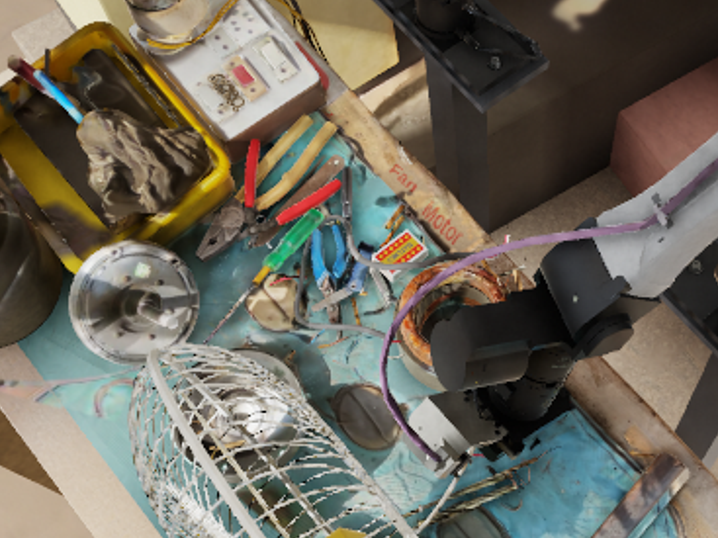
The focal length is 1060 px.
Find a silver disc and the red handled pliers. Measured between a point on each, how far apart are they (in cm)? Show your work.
Silver disc: pixel (155, 292), depth ≈ 103.2 cm
Red handled pliers: pixel (304, 208), depth ≈ 111.4 cm
Offset in the image plane ≈ 16.2 cm
Depth offset = 111.4 - 103.2 = 8.2 cm
Total distance = sqrt(offset in the image plane^2 + depth offset^2) = sqrt(16.2^2 + 8.2^2) = 18.2 cm
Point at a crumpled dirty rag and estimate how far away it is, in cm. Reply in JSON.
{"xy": [169, 161], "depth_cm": 106.7}
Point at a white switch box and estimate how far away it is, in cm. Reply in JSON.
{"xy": [276, 67], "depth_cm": 113.2}
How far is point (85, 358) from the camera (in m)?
1.072
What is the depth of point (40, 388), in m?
1.063
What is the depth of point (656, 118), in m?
1.977
